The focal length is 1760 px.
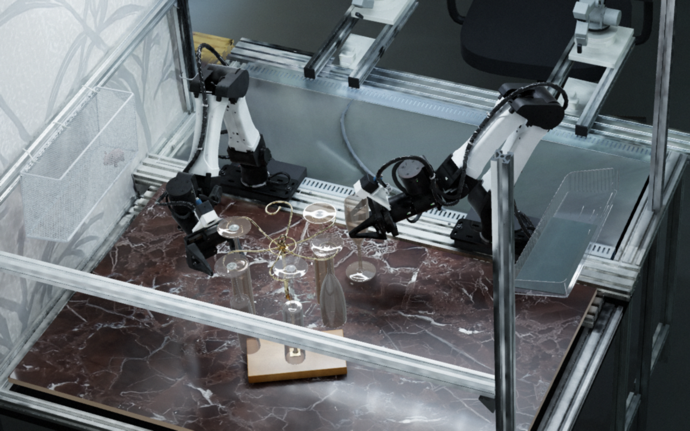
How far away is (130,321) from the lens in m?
3.924

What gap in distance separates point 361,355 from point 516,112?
777 millimetres

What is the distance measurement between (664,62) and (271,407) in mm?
1133

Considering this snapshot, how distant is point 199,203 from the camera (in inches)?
147.24

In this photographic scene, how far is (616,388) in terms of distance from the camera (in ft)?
13.936

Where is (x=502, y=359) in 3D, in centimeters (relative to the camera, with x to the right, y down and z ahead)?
(27.7, 25.4, 310.6)

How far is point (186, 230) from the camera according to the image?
3821mm

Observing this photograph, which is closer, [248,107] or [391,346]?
[391,346]

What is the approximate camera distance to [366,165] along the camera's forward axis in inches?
169.61

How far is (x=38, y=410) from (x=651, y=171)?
4.843 ft

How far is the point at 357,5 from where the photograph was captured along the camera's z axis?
4.601m

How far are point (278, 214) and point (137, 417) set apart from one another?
69.1 centimetres

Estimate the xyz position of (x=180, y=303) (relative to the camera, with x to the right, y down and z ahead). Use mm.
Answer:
(-317, 169, 3392)

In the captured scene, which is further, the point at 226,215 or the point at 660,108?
the point at 226,215

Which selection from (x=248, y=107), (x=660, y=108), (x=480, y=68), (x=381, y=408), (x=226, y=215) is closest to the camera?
(x=381, y=408)

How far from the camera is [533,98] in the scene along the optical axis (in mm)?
3789

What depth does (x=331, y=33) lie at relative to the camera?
467.4 centimetres
